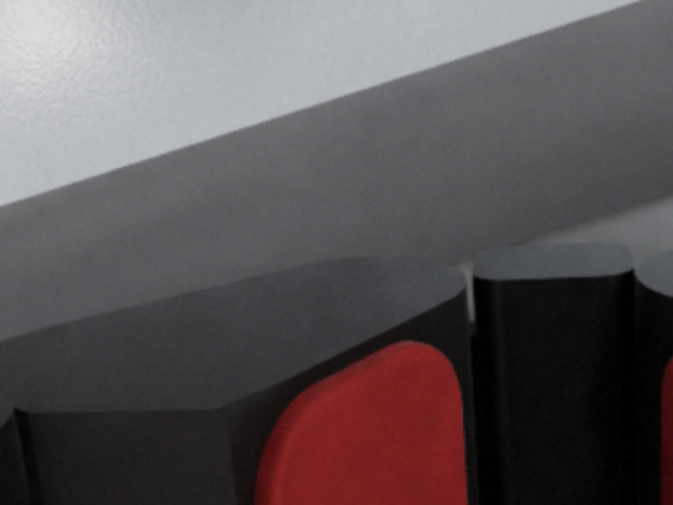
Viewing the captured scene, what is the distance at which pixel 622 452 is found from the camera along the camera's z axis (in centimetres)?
13.4

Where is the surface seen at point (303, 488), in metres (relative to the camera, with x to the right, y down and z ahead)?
(-0.003, 0.021, 0.104)

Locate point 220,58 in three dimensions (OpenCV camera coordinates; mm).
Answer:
(-81, -138, 847)

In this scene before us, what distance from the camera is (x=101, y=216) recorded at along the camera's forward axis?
652mm

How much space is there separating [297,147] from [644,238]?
49.1 cm

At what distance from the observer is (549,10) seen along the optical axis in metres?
0.809

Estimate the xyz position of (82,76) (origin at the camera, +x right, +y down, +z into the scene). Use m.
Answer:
(-0.180, -0.126, 0.862)

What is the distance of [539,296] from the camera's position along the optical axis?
13.0 centimetres

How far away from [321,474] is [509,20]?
2.436 feet

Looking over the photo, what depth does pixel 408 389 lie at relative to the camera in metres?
0.115

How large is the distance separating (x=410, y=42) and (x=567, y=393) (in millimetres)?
715

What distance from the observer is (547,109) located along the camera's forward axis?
0.502 metres

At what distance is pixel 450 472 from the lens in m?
0.122

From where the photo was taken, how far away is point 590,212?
31.9cm

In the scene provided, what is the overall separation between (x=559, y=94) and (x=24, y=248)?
294 mm

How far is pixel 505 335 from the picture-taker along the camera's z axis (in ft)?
0.433
